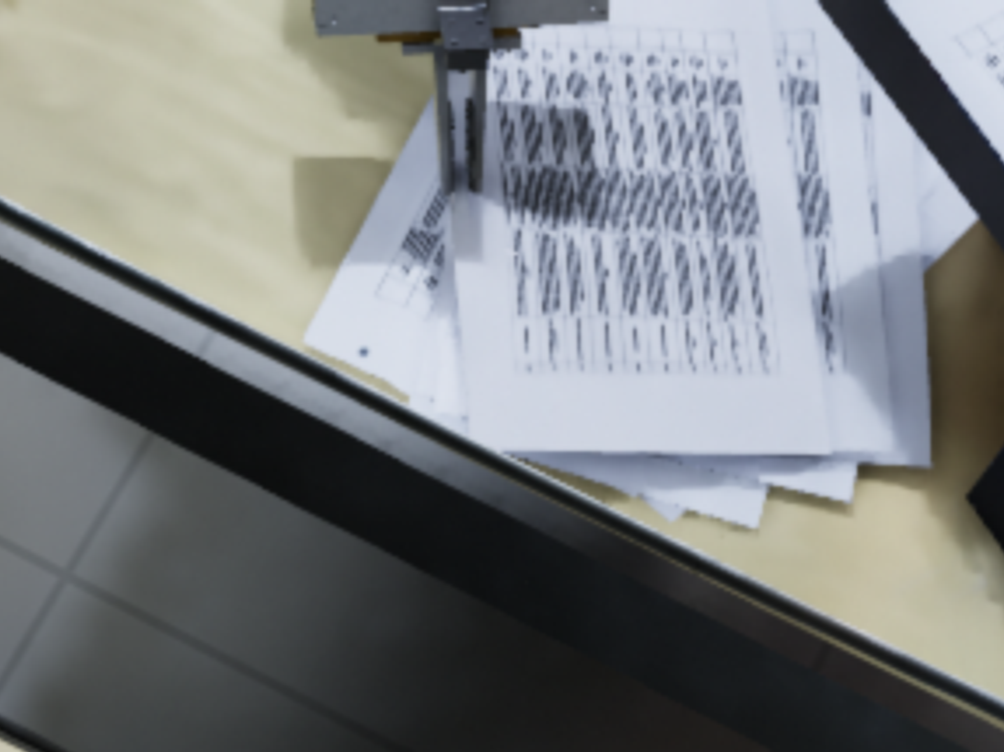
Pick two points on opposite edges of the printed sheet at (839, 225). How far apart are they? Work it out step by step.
Actual size ≈ 4.3 cm
Edges: (801, 231), (870, 221)
Size in pixels = sqrt((870 - 801)^2 + (231 - 221)^2) = 70 px
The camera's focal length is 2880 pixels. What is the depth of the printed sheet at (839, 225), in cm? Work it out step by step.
Depth = focal length * actual size / size in pixels = 2880 * 4.3 / 70 = 176.9 cm
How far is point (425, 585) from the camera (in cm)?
246.8
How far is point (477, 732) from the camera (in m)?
2.422
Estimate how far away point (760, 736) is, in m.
1.475
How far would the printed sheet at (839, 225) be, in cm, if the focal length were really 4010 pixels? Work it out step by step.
Depth = focal length * actual size / size in pixels = 4010 * 4.3 / 70 = 246.3 cm
